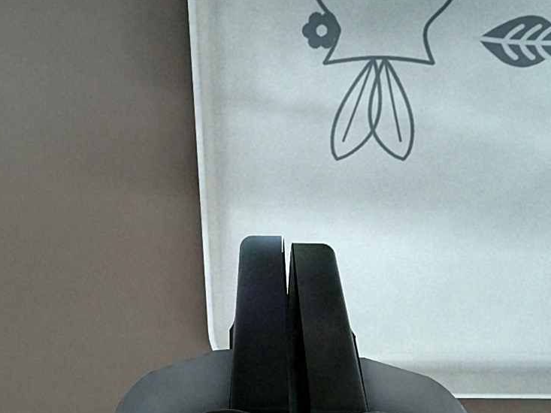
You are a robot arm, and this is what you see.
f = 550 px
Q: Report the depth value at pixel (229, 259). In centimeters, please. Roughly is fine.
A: I'd estimate 21 cm.
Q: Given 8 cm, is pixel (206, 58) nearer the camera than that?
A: No
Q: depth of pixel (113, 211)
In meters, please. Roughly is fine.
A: That's 0.21 m.
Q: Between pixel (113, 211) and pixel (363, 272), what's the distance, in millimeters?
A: The distance is about 99 mm.
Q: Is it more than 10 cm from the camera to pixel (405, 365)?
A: Yes
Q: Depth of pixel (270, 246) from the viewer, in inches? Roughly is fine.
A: Looks like 3 in.
